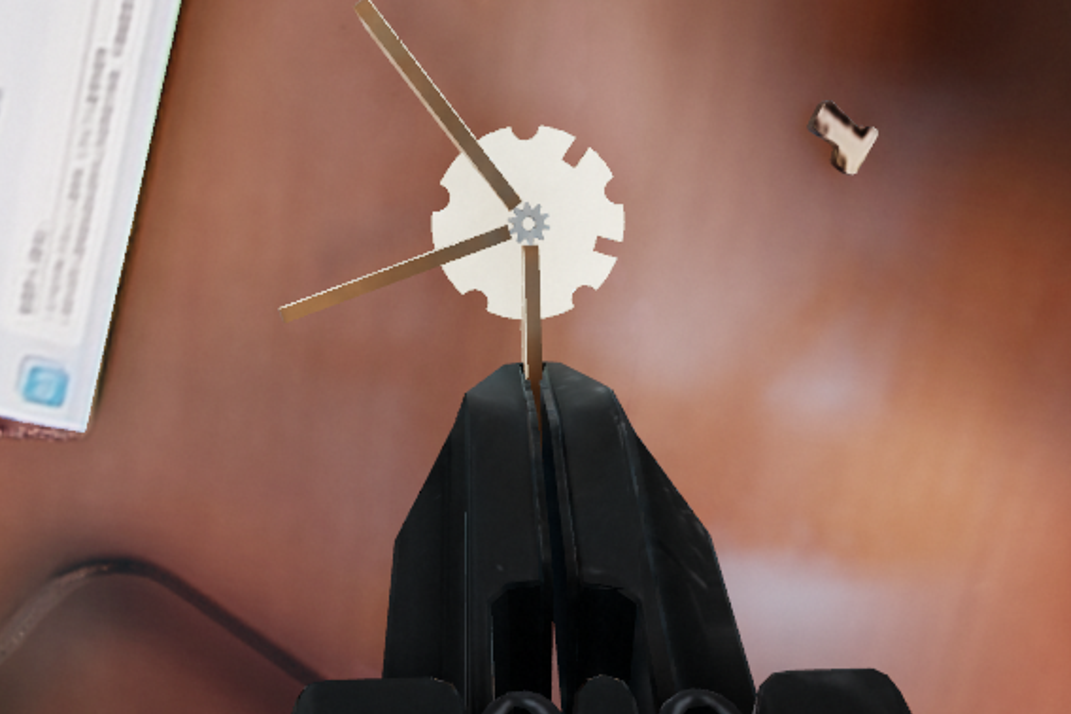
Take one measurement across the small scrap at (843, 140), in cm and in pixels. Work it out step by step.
Actual span ≈ 1.1 cm
Opposite edges: (810, 120), (866, 155)
Span in pixels = √((866 - 810)² + (155 - 120)²) = 66 px
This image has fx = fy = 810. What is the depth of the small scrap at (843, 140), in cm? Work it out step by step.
Distance from the camera = focal length × actual span / span in pixels = 810 × 1.1 / 66 = 13.5 cm
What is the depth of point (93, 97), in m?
0.13
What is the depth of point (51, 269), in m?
0.14
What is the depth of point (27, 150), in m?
0.13
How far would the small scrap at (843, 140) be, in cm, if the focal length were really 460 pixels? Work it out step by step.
Distance from the camera = focal length × actual span / span in pixels = 460 × 1.1 / 66 = 7.7 cm
